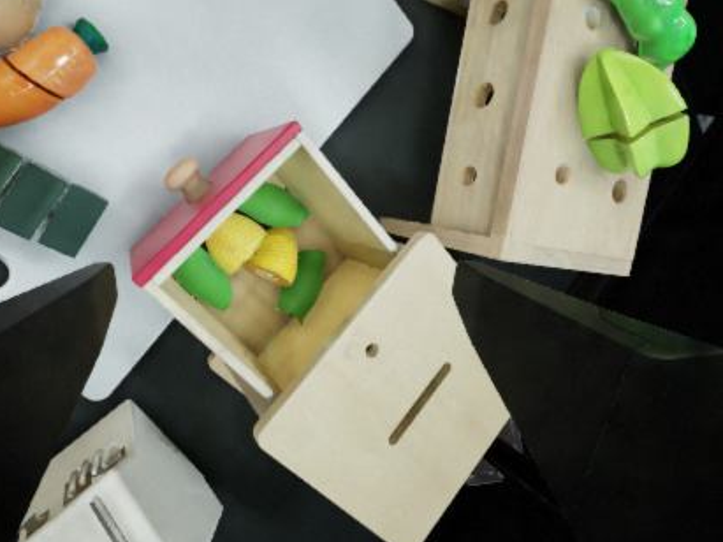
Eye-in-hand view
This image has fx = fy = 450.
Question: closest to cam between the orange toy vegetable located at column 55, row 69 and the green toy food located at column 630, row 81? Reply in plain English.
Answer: Looks like the orange toy vegetable.

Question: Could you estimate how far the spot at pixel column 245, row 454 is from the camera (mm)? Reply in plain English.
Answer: 359 mm or so.

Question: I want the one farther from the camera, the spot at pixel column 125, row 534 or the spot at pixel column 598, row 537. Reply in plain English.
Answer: The spot at pixel column 125, row 534, I'd say.

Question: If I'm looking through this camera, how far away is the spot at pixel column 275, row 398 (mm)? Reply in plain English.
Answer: Approximately 249 mm.

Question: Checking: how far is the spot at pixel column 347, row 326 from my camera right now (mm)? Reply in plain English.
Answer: I'd estimate 249 mm.

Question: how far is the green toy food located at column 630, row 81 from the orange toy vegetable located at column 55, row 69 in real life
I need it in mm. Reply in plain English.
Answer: Looks like 307 mm.

